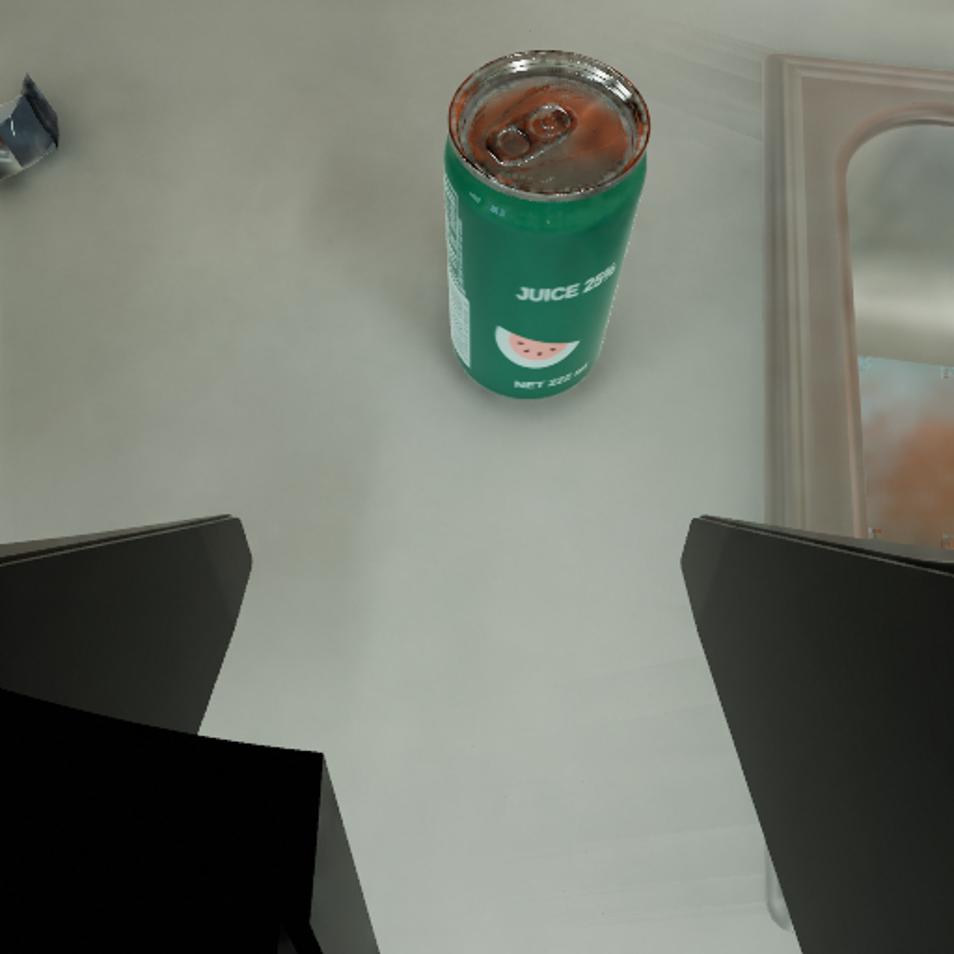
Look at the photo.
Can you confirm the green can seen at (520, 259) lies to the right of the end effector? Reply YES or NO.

YES

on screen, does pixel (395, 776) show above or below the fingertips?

Below

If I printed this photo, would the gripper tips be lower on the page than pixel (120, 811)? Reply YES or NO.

NO

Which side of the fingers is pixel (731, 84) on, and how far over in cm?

Right by 12.1 cm

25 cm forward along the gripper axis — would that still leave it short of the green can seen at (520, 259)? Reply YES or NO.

NO

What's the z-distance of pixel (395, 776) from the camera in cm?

Approx. 23.3 cm

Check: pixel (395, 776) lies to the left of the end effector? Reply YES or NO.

YES

